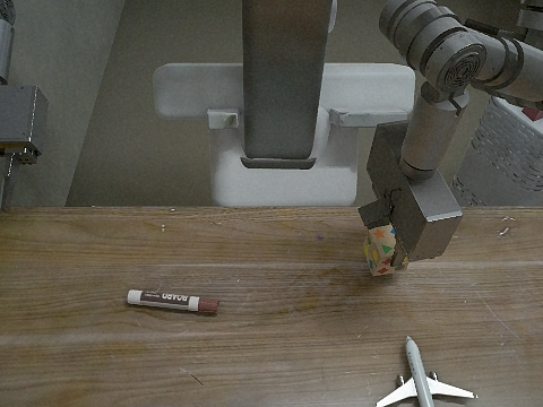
Which one's further back, point 51,46 or the marker at 192,304?
[A] point 51,46 [B] the marker at 192,304
A
What is the distance between the camera and the toy airplane at 416,389?
[A] 108 centimetres [B] 176 centimetres [C] 66 centimetres [D] 40 centimetres
C
How far into the scene is point 492,296, counting from the camera?
[A] 166 centimetres [B] 76 centimetres [C] 789 centimetres [D] 361 centimetres
B
Estimate the true distance between point 341,201 and the toy airplane at 416,389.
[A] 117 centimetres [B] 54 centimetres
B
Measure how far the marker at 192,304 and point 51,46 are from each other.
[A] 138 centimetres [B] 91 centimetres
A
Measure how far point 347,84 and point 336,328 are from each other.
[A] 36 centimetres [B] 53 centimetres
B
